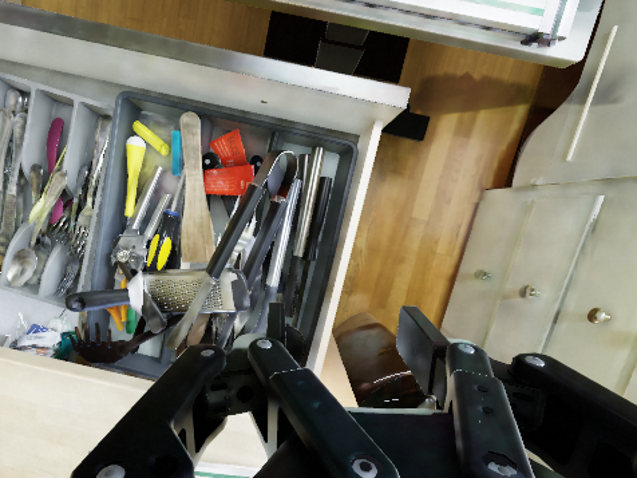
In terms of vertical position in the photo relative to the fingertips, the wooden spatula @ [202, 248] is further up.
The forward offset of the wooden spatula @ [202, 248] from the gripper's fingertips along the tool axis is 14.2 in.
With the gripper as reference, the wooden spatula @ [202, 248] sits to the left.
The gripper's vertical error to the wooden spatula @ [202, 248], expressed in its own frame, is 2.2 in down.
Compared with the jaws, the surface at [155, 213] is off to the left.
